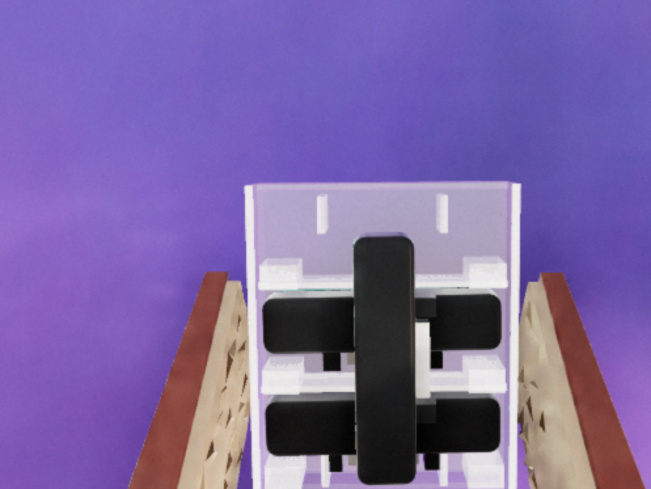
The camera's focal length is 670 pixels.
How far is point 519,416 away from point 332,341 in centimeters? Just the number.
3.3
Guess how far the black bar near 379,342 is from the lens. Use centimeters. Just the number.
10.2
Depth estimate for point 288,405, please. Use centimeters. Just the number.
11.2
